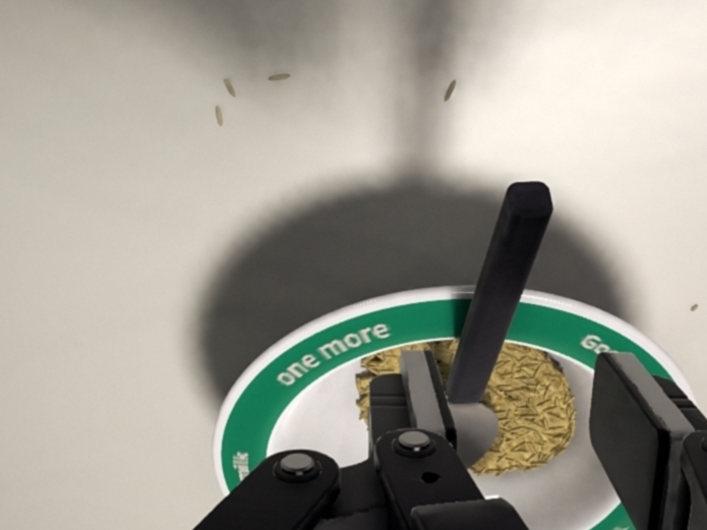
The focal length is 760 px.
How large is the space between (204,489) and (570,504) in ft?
0.542

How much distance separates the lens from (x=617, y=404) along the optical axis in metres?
0.146

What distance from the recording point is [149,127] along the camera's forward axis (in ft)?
0.777

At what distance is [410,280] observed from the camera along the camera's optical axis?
0.274m

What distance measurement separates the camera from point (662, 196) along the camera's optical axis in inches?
9.85

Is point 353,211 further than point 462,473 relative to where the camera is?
Yes

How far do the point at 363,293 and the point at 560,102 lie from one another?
96mm

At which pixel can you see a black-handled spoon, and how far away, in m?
(477,336), 0.204 m

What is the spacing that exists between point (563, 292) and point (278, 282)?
0.103m

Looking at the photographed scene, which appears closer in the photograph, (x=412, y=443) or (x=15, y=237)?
(x=412, y=443)

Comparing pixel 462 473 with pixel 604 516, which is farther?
pixel 604 516

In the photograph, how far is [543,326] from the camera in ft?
0.728

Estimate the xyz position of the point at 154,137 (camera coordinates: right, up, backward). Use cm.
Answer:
(-6.3, 4.0, -23.9)

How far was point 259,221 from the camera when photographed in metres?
0.258

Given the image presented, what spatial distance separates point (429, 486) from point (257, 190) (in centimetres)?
16.0

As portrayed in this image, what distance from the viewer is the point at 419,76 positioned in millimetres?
225

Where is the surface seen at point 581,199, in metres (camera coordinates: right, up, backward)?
(0.075, 0.021, -0.251)

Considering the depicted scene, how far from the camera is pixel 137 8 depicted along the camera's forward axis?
0.701ft
